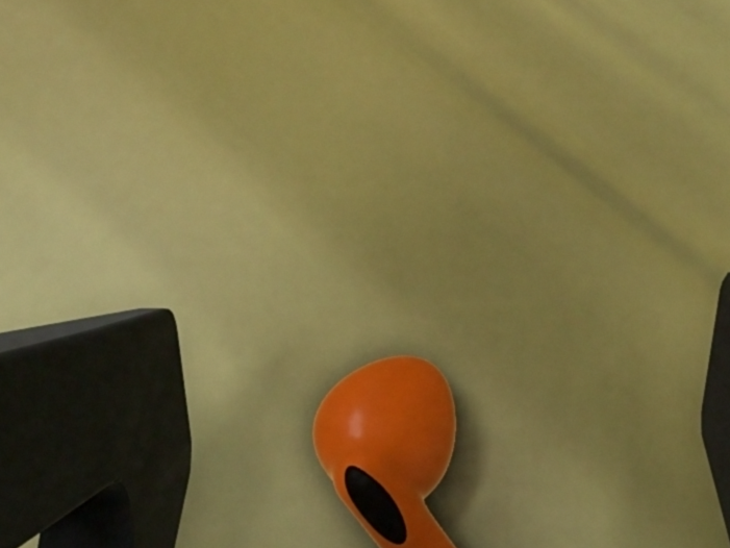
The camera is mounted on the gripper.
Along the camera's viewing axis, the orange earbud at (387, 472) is 92 mm out.
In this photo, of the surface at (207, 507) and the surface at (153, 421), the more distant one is the surface at (207, 507).
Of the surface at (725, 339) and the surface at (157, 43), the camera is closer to the surface at (725, 339).
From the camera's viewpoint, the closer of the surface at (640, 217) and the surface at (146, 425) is the surface at (146, 425).
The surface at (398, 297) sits 113 mm from the camera.
